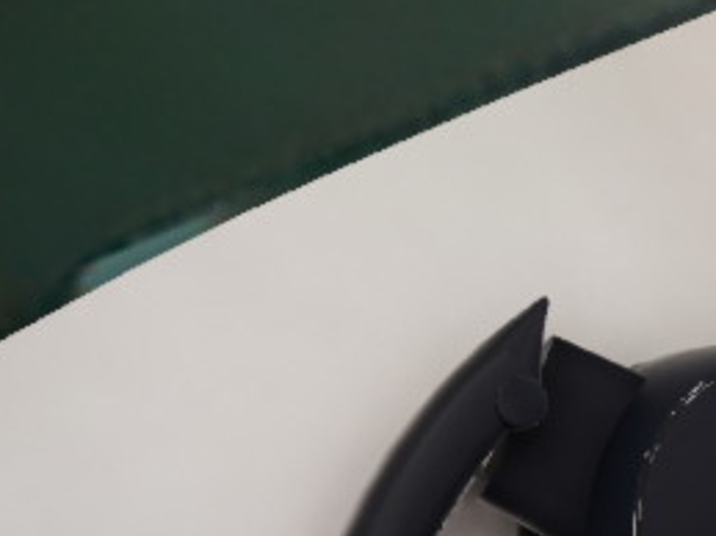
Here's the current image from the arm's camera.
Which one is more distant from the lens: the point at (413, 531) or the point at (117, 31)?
the point at (117, 31)

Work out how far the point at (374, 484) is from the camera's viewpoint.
about 14.8 centimetres

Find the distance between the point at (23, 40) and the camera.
about 20.2 centimetres

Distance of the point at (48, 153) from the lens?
about 19.6 centimetres

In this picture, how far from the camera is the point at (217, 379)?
about 18.1 centimetres

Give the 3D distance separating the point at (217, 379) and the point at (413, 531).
about 5.3 centimetres

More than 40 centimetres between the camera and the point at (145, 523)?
no

